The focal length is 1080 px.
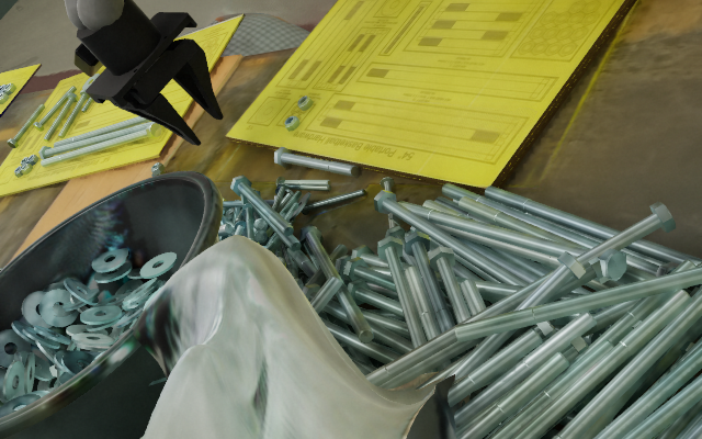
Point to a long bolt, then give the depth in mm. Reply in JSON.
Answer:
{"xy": [504, 199], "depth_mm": 742}

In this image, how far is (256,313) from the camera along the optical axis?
0.568 m

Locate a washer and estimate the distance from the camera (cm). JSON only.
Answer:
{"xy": [150, 269], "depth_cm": 79.4}

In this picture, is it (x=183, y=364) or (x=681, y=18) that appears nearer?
(x=183, y=364)

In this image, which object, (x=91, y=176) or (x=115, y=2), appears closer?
(x=115, y=2)

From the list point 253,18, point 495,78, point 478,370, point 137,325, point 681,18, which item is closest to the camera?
point 478,370

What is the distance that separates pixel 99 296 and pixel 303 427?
0.372 m

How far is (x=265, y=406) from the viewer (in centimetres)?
53.4

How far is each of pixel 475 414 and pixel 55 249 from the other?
397 mm

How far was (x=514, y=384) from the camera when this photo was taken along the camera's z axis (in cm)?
58.5

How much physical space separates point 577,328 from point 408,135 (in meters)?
0.332

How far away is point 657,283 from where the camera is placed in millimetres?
566

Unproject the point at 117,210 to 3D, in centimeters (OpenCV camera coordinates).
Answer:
(-17.9, -0.7, 82.9)

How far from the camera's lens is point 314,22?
2.923m

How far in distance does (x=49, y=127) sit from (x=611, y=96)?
0.853 metres

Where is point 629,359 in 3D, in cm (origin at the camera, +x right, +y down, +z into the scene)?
(14.5, 7.3, 56.5)

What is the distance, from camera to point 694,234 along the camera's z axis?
2.101 feet

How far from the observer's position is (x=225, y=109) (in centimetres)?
113.6

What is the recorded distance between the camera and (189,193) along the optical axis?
777 millimetres
